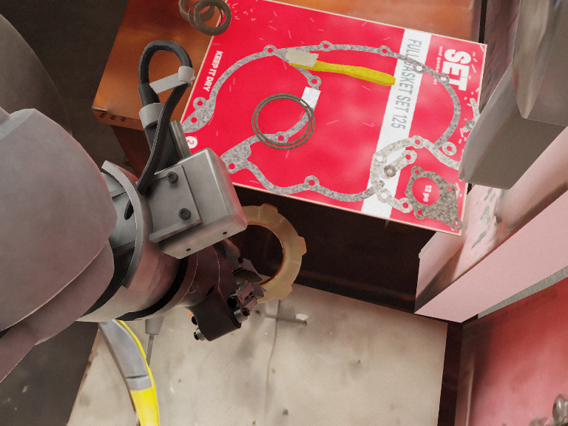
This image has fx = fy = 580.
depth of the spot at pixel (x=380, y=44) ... 642 mm
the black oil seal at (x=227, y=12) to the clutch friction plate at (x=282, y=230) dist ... 264 mm
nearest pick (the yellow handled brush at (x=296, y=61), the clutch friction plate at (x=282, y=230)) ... the clutch friction plate
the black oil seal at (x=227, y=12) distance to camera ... 636 mm
